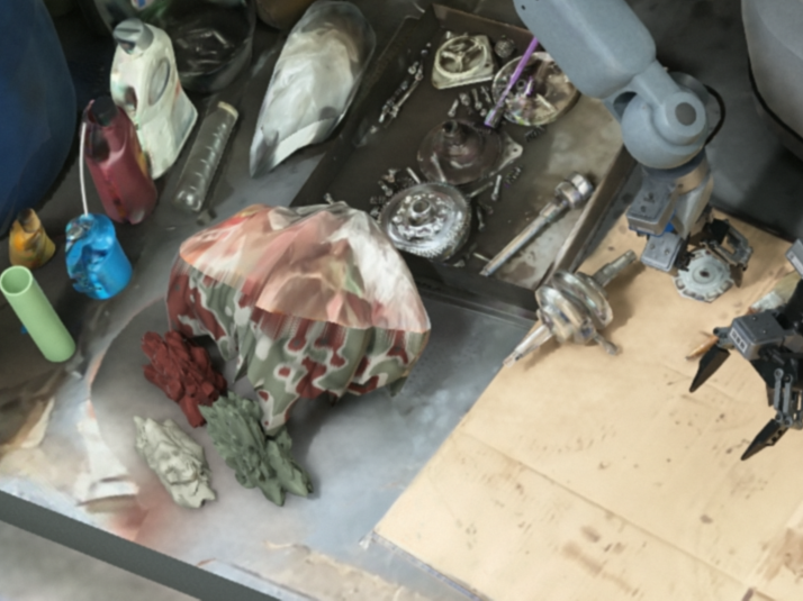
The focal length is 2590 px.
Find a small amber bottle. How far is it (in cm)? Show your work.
Pixel: (29, 238)
Edges: (13, 222), (40, 266)
Apparent size = sqrt((40 - 13)^2 + (266 - 222)^2) = 52 px
Real size ≈ 7.0 cm
Depth = focal length * real size / apparent size = 2590 * 7.0 / 52 = 348.7 cm
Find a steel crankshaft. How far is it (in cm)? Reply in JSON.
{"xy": [576, 308], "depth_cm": 306.1}
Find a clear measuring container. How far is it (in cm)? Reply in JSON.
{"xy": [220, 112], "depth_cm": 341.0}
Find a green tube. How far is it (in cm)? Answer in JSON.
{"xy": [54, 345], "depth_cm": 325.4}
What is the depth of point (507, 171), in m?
3.297
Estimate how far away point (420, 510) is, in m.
3.035
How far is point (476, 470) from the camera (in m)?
3.051
